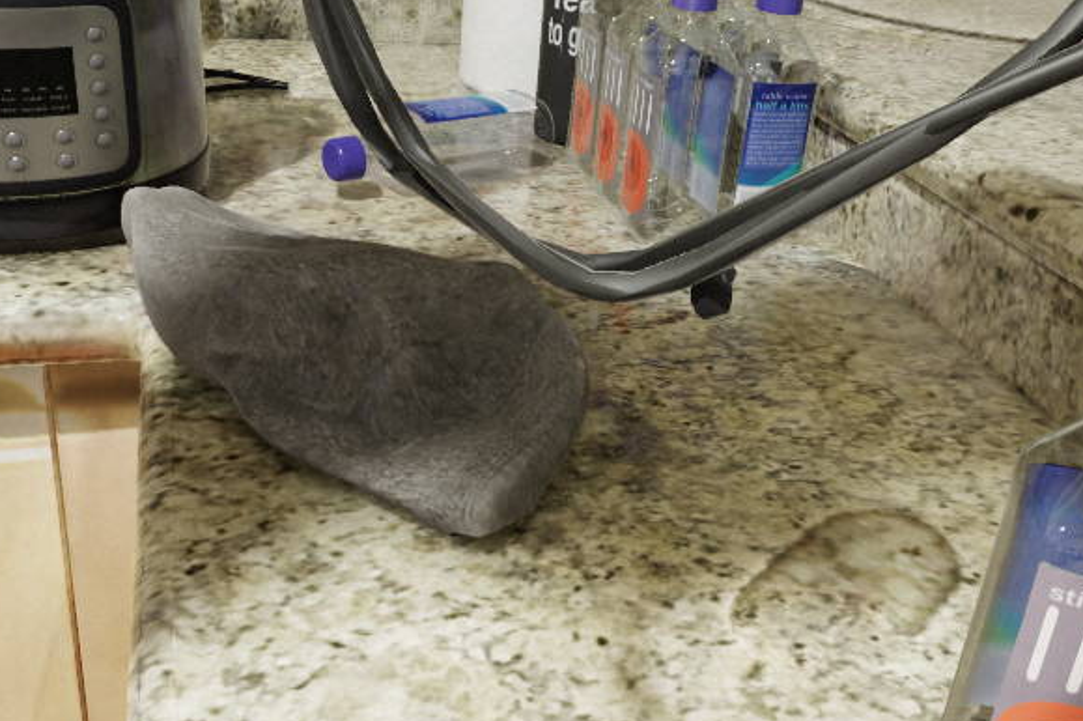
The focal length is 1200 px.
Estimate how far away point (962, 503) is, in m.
0.58
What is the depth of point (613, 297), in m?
0.20
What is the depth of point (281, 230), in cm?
71.3
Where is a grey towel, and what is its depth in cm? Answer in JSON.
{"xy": [452, 387], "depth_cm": 56.7}
